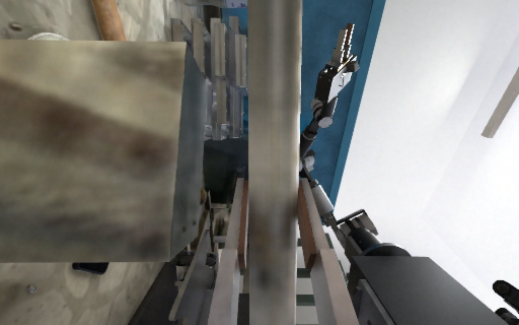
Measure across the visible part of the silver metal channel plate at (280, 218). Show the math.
True span ≈ 2.9 cm
Edge pixels: (248, 162), (299, 162)
Span in the image = 299 − 248 = 51 px
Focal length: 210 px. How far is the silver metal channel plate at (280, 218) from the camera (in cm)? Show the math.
Depth = focal length × true span / span in the image = 210 × 2.9 / 51 = 11.9 cm
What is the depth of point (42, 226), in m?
0.140
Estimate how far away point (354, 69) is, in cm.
56.6
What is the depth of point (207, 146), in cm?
98.5
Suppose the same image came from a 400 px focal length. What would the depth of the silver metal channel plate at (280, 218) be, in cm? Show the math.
Depth = focal length × true span / span in the image = 400 × 2.9 / 51 = 22.7 cm
